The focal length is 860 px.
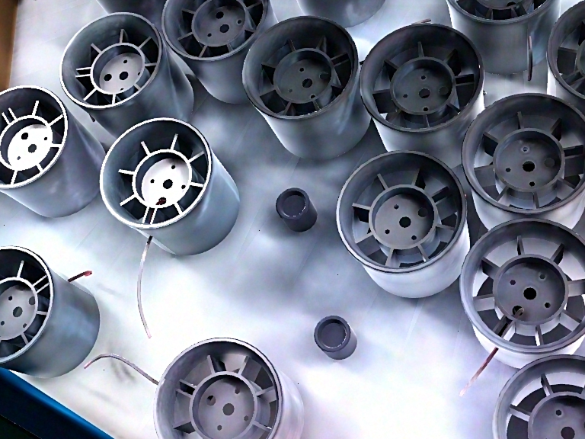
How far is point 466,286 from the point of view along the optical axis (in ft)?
1.15

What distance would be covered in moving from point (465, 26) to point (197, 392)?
0.21m

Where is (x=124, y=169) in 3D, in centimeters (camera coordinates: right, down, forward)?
(-8.3, -2.5, 42.4)

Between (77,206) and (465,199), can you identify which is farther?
(77,206)

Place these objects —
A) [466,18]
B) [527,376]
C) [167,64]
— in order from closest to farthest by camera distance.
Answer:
1. [527,376]
2. [466,18]
3. [167,64]

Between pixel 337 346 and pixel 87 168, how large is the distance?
16.5cm

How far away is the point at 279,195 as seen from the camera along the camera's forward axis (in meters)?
0.42

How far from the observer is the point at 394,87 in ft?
1.31

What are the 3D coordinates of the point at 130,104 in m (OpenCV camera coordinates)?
(-0.080, -0.057, 0.424)

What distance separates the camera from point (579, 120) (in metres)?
0.36

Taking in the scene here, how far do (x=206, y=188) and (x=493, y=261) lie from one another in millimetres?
134

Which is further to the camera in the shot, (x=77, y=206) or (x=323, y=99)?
(x=77, y=206)

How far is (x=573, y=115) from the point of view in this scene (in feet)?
1.20

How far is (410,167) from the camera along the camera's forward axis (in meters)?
0.38

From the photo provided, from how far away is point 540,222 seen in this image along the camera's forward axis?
13.80 inches

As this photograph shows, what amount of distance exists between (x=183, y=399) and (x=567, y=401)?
0.16 metres

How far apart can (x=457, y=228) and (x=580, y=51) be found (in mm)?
101

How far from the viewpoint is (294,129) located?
1.336ft

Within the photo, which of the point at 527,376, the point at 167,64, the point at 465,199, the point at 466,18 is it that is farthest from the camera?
the point at 167,64

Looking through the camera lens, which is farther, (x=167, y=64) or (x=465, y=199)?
(x=167, y=64)

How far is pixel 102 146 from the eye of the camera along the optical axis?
0.48 metres

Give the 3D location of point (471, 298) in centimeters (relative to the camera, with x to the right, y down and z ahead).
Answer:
(7.4, 3.3, 35.2)

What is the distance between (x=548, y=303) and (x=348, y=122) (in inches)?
5.00
